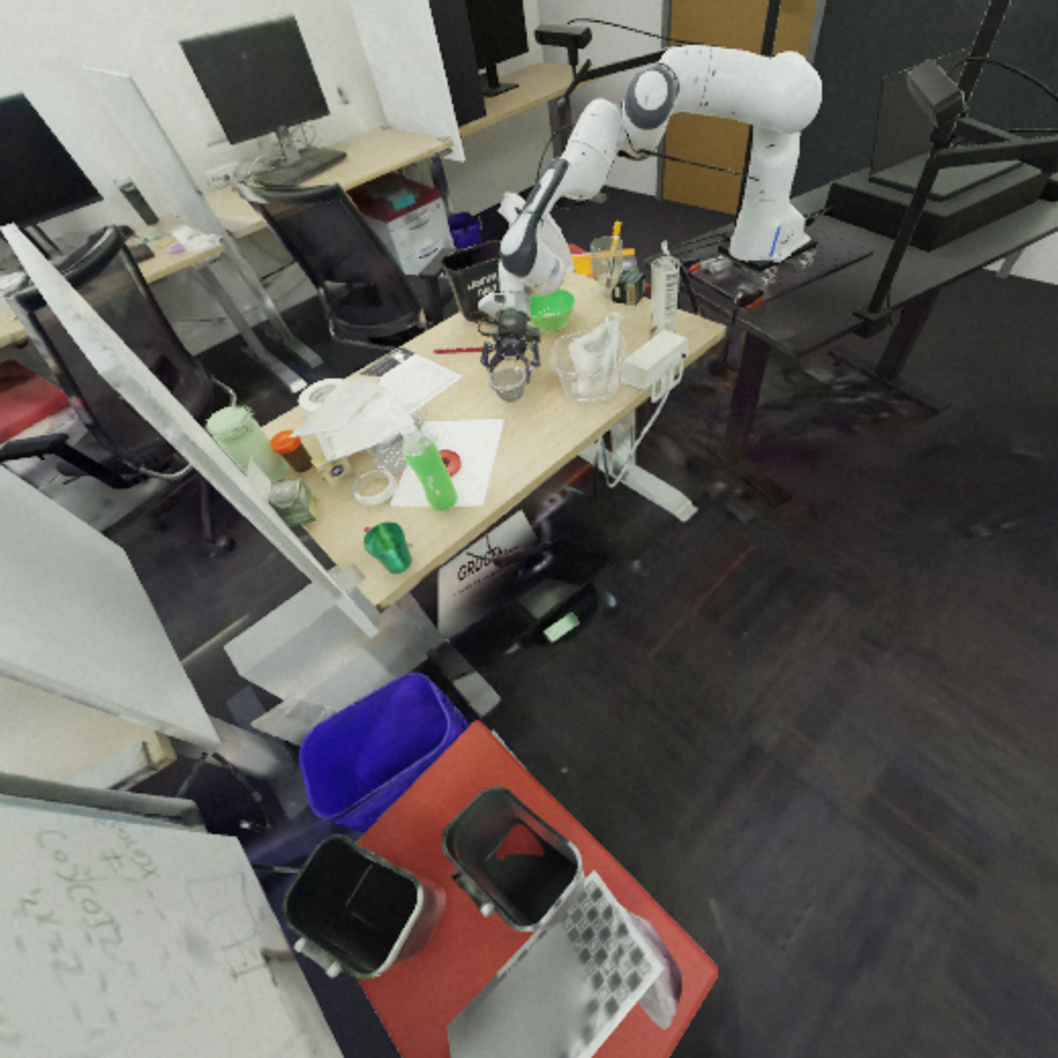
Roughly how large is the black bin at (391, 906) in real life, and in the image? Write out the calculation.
Actual size ≈ 22.0 cm
Opposite edges: (293, 881), (423, 950)
Size in the image = √((423 − 293)² + (950 − 881)²) = 147 px
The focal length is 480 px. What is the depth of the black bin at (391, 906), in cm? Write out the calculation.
Depth = focal length × actual size / size in the image = 480 × 22.0 / 147 = 71.8 cm
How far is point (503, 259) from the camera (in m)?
1.115
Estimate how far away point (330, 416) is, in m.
1.128
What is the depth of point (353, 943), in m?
0.720
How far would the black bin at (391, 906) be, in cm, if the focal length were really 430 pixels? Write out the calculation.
Depth = focal length × actual size / size in the image = 430 × 22.0 / 147 = 64.4 cm
